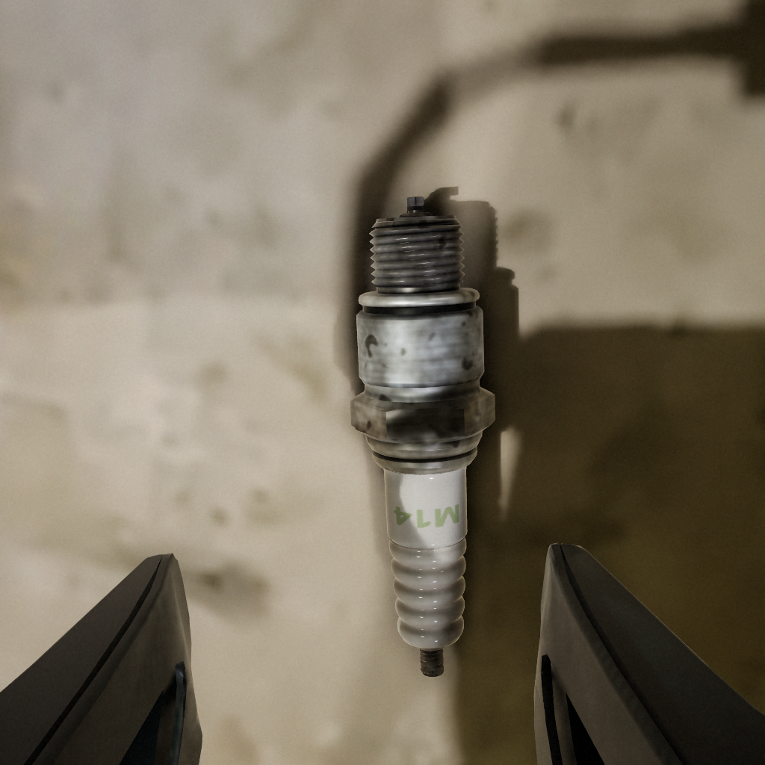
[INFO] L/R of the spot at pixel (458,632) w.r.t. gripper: right
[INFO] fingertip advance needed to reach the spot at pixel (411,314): 41 millimetres
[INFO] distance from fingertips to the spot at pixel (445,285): 51 millimetres
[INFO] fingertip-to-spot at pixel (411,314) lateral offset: 8 millimetres to the right
